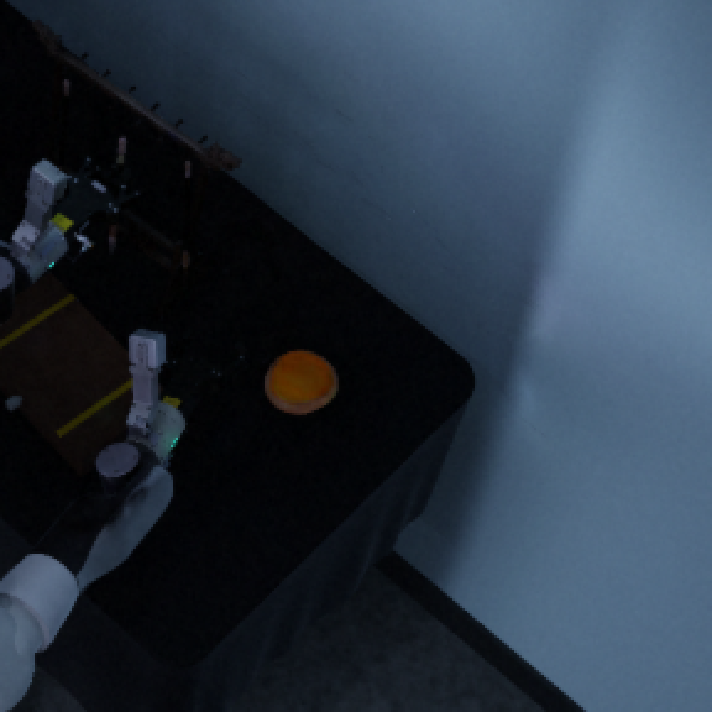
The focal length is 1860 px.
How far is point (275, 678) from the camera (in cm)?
318.0
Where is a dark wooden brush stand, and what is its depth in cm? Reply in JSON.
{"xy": [154, 238], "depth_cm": 262.1}
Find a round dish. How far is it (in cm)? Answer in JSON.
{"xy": [307, 394], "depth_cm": 260.8}
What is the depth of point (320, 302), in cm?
269.8
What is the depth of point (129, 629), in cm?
241.9
